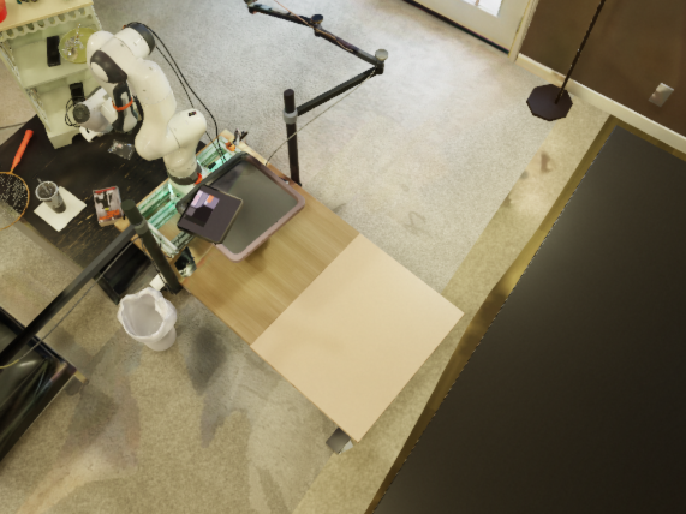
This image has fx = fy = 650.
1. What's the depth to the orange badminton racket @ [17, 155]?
2.98 m
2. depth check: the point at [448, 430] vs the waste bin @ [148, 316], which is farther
the waste bin @ [148, 316]
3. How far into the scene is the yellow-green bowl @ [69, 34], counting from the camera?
2.77 m
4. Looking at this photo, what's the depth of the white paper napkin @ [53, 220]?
2.88 m
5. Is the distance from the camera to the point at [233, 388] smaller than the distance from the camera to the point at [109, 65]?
no
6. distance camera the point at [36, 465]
2.87 m
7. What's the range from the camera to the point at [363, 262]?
2.50 m
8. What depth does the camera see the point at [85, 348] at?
3.09 m
